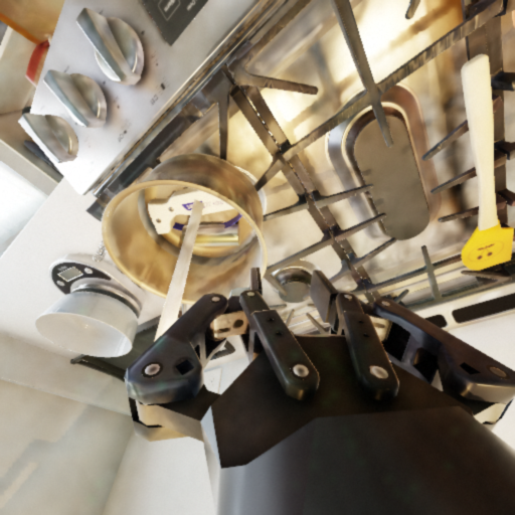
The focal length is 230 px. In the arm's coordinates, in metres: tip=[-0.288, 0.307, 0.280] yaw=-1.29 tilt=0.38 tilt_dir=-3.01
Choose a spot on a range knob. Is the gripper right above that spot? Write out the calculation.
Range knob: pixel (41, 131)
Spot straight below the gripper: (276, 163)
Offset right in the picture ≈ -0.286 m
Offset up in the picture ≈ 0.037 m
Picture right, in the arm's axes = (cos(yaw), sin(yaw)) = (cos(-1.29), sin(-1.29)) = (0.277, -0.961)
Picture up, in the arm's axes = (-sin(yaw), cos(yaw)) = (0.961, 0.277)
Move = offset right × picture right + offset up × picture up = -0.286 × (0.277, -0.961) + 0.037 × (0.961, 0.277) = (-0.044, 0.285) m
New position = tip + move = (-0.288, 0.307) + (-0.044, 0.285) = (-0.332, 0.592) m
Length of the move = √((-0.044)² + 0.285²) = 0.288 m
Lined up (within 0.02 m)? 0.288 ≥ 0.02, so no
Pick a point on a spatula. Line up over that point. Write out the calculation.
Spatula: pixel (489, 242)
Spot straight below the gripper: (276, 163)
Offset right in the picture ≈ 0.324 m
Offset up in the picture ≈ -0.055 m
Picture right, in the arm's axes = (cos(yaw), sin(yaw)) = (cos(-1.29), sin(-1.29)) = (0.277, -0.961)
Picture up, in the arm's axes = (-sin(yaw), cos(yaw)) = (0.961, 0.277)
Move = offset right × picture right + offset up × picture up = 0.324 × (0.277, -0.961) + (-0.055) × (0.961, 0.277) = (0.037, -0.327) m
New position = tip + move = (-0.288, 0.307) + (0.037, -0.327) = (-0.251, -0.020) m
Length of the move = √(0.037² + (-0.327)²) = 0.329 m
Lined up before the move (within 0.02 m)? 0.329 ≥ 0.02, so no
